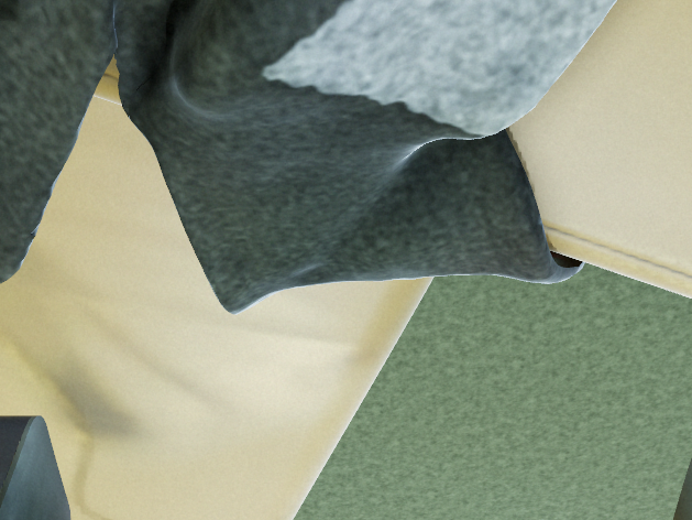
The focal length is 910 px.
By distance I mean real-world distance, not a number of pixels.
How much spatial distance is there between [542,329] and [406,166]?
1006 millimetres

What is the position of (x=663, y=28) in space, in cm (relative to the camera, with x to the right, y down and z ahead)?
(5.3, -3.9, 15.3)

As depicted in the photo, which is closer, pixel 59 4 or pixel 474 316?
pixel 59 4

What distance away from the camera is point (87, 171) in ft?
1.430

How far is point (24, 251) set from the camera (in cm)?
15.8

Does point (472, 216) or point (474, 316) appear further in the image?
point (474, 316)

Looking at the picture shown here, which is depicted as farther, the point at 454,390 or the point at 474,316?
the point at 454,390

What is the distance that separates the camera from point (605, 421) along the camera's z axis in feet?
4.057

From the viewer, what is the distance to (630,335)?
1141 millimetres

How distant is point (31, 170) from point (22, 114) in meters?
0.010

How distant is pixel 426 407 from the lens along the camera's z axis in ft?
4.003

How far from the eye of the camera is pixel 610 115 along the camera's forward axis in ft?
0.535

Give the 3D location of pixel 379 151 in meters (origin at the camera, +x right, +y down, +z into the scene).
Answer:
(0.005, -0.018, 0.150)

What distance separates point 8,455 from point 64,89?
0.063m

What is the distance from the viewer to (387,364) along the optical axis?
1172 mm

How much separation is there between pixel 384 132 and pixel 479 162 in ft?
0.090

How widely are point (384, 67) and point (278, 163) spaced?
0.092ft

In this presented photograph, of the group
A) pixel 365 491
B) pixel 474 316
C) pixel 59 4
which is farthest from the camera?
pixel 365 491

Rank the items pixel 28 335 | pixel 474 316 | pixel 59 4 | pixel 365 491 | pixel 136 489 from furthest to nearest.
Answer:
pixel 365 491, pixel 474 316, pixel 136 489, pixel 28 335, pixel 59 4

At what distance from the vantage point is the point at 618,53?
15.6 centimetres

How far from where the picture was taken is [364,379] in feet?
1.801

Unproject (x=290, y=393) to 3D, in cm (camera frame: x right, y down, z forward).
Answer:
(-3.3, 8.0, 53.7)

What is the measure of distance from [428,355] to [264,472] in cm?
60.2
